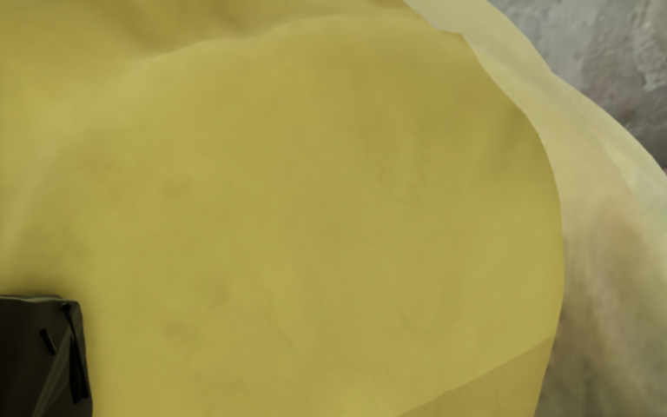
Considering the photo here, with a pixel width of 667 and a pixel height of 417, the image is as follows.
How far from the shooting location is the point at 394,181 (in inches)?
3.56

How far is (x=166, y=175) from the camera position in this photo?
0.266 ft

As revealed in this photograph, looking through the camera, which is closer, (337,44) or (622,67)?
(337,44)

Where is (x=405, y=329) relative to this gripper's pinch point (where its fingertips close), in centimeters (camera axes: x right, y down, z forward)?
(0.8, -0.1, 2.3)

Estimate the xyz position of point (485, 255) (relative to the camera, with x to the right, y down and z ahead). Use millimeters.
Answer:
(18, 6, 92)

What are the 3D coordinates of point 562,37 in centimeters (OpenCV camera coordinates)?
(5.3, -4.0, 17.7)

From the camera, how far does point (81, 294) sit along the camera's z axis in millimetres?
80

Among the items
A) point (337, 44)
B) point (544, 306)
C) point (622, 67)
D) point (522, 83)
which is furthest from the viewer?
point (622, 67)

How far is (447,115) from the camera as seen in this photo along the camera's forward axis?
0.080 metres

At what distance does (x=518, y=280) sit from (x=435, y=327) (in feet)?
0.047

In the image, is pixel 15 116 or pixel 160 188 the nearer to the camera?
pixel 15 116

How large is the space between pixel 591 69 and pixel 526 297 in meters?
0.113

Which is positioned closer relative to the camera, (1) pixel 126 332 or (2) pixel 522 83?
(2) pixel 522 83

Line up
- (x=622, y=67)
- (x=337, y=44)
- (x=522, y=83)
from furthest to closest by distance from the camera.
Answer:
(x=622, y=67), (x=337, y=44), (x=522, y=83)

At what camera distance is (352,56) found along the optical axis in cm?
7.3

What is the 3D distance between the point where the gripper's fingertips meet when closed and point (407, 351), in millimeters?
25

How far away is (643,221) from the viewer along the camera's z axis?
1.01 inches

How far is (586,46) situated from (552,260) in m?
0.111

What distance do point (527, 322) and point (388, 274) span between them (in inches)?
0.72

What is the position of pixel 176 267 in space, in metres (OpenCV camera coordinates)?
(-0.018, 0.007, 0.089)

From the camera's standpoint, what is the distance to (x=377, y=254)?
98 millimetres

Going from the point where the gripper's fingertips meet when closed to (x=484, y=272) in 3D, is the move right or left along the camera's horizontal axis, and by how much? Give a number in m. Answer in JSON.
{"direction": "right", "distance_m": 0.017}

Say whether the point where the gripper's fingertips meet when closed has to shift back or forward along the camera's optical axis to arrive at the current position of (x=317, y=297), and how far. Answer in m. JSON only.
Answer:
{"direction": "forward", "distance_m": 0.022}

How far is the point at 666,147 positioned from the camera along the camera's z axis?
215 mm

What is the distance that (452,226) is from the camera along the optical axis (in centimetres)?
9.2

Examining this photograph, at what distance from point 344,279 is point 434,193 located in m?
0.018
